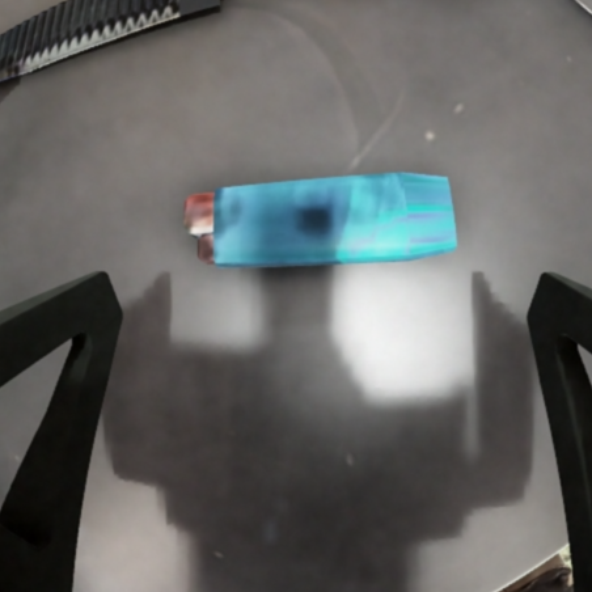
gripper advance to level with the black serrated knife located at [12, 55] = 0.106 m
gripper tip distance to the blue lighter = 0.040 m
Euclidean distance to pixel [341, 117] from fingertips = 0.077 m
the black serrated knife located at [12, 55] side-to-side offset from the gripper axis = Left by 0.162 m
